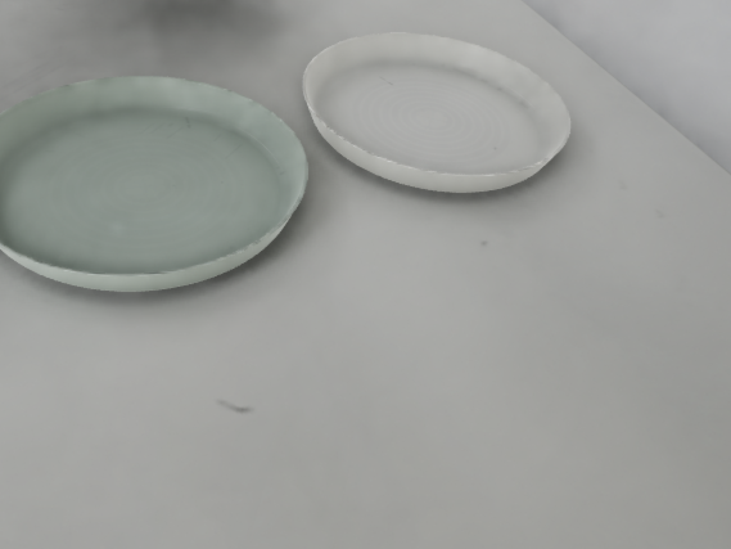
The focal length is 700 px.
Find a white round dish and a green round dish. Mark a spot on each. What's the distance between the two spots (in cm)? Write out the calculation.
White round dish: at (369, 103), depth ≈ 50.0 cm
Green round dish: at (113, 142), depth ≈ 43.1 cm
Difference in the image plane ≈ 16.3 cm
Depth difference = 50.0 - 43.1 = 6.9 cm
Total distance = √(difference in the image plane² + depth difference²) = √(16.3² + 6.9²) = 17.7 cm
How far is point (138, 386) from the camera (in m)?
0.311
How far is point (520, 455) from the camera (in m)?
0.309
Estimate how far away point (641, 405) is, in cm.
33.8
